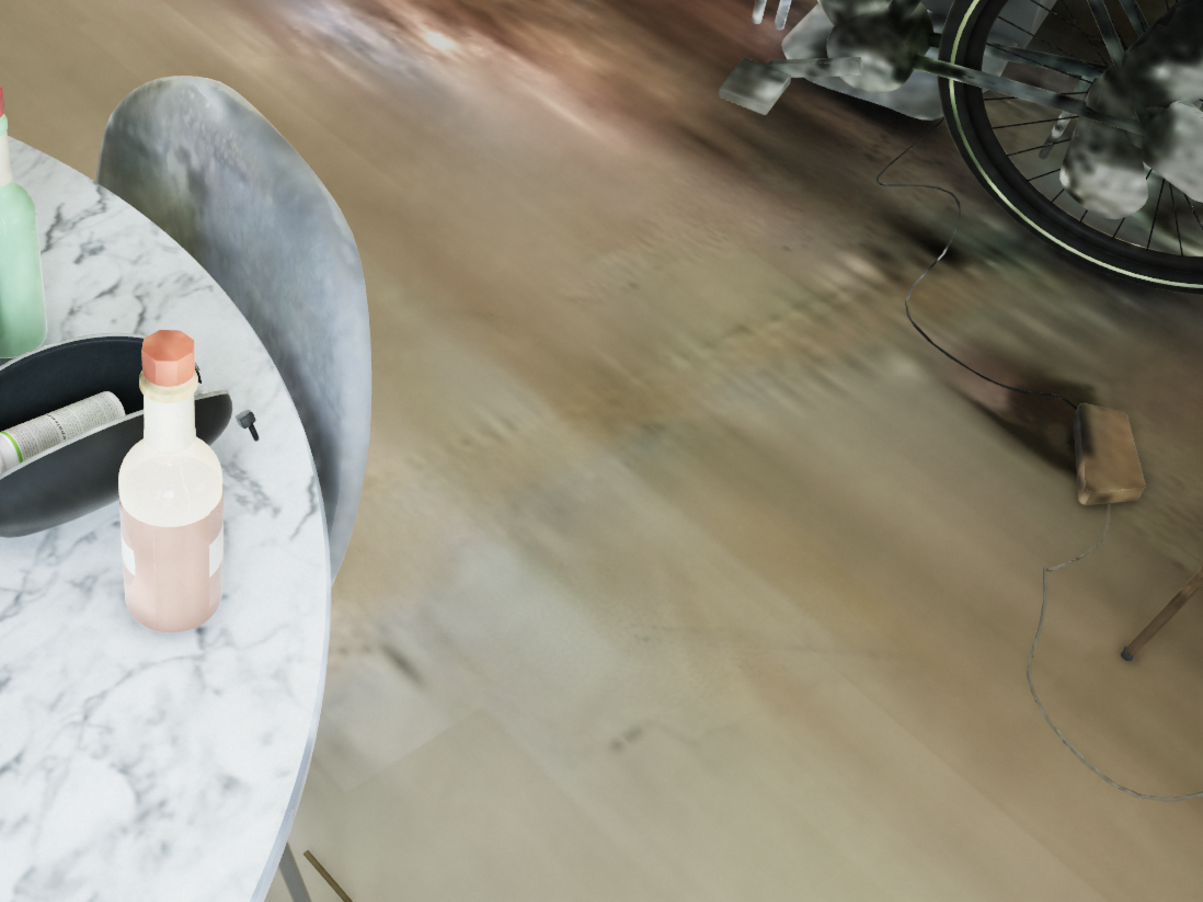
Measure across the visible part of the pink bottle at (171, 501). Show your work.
Real span: about 4.9 cm
Edges: (119, 501), (223, 501)
Span in pixels = 223 - 119 = 104 px
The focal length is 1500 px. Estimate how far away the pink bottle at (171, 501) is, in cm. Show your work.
Depth = focal length * real span / span in pixels = 1500 * 4.9 / 104 = 70.7 cm
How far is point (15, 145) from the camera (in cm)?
109.9
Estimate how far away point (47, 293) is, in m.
0.97
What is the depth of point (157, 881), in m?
0.67
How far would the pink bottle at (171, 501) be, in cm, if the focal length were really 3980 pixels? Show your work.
Depth = focal length * real span / span in pixels = 3980 * 4.9 / 104 = 187.5 cm
